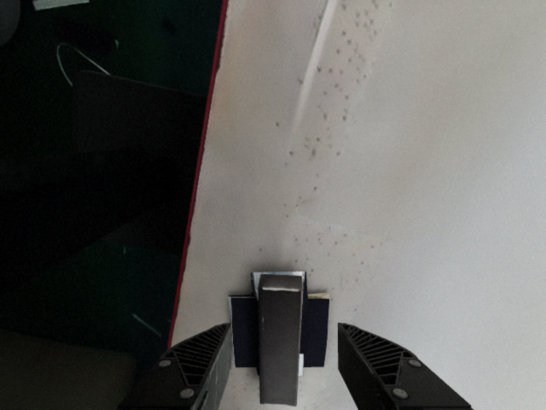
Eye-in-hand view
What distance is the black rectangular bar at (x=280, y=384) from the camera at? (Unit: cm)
26.3 centimeters.
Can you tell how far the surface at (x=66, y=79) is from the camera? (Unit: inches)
39.2 inches.
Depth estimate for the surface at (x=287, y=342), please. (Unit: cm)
24.3 centimeters.
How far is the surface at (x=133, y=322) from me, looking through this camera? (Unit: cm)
131.9 centimeters.
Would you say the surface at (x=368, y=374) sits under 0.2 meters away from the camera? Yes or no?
Yes.
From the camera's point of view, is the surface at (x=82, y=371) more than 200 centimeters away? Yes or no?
No.
